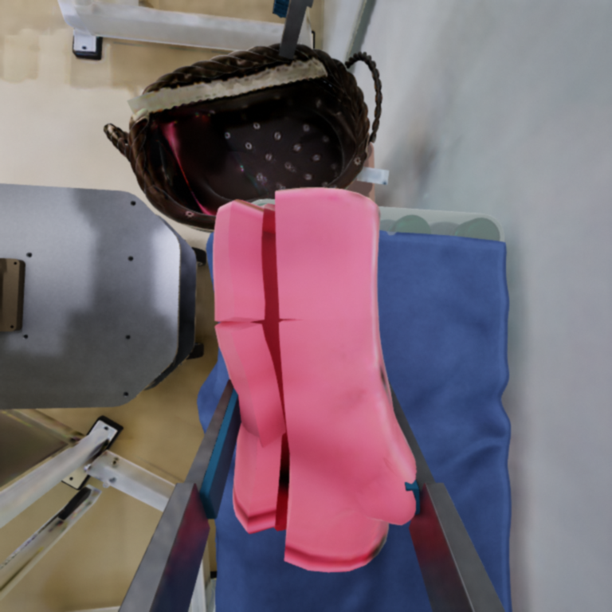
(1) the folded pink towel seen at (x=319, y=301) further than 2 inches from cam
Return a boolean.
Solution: true
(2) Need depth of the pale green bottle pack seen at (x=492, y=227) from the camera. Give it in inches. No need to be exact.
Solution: 9 inches
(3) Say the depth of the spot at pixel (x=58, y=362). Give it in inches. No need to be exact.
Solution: 25 inches
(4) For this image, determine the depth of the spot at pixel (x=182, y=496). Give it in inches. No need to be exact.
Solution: 3 inches
